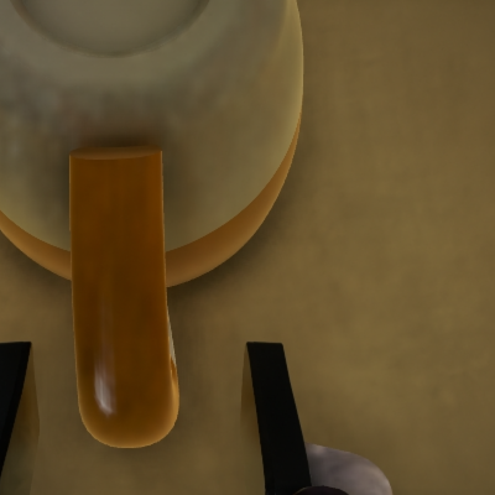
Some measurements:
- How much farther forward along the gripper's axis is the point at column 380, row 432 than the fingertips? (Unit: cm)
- 3.8 cm
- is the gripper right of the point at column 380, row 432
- nope
